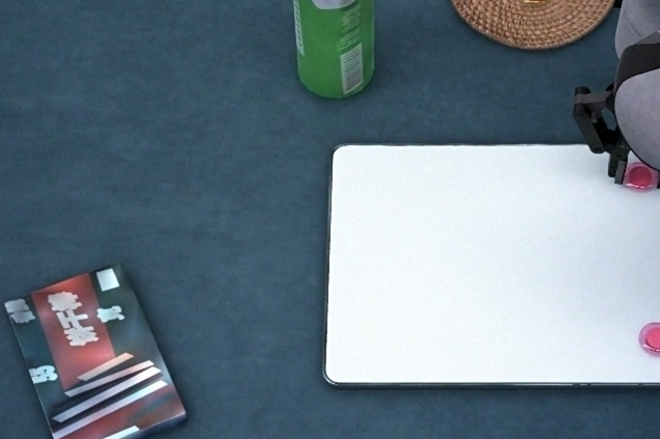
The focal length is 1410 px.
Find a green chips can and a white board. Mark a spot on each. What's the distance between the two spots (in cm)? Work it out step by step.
Green chips can: at (348, 52), depth ~ 118.9 cm
White board: at (472, 221), depth ~ 116.9 cm
Difference in the image plane ~ 17.6 cm
Depth difference = 118.9 - 116.9 = 2.0 cm
Distance = sqrt(difference in the image plane**2 + depth difference**2) = sqrt(17.6**2 + 2.0**2) = 17.7 cm
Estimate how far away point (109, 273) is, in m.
1.134
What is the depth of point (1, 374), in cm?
110.8
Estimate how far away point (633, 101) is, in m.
0.868
